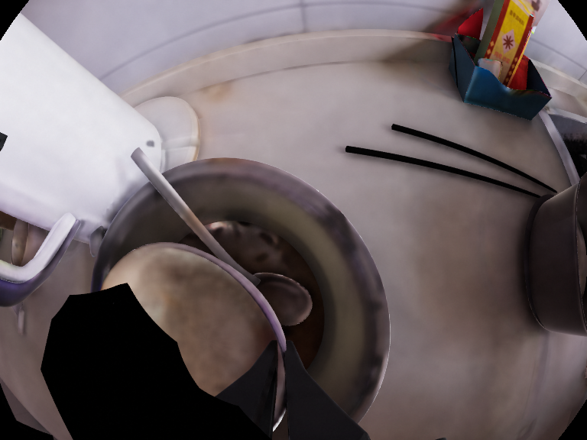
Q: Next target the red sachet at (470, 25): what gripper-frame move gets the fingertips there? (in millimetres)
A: right 218 / up 280 / forward 117
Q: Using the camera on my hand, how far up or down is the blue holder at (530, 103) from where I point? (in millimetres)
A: up 197
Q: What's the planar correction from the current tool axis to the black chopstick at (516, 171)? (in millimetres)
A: right 252 / up 102
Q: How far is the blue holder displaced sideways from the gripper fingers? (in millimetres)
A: right 311
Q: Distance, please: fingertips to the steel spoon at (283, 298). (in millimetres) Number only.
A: 64
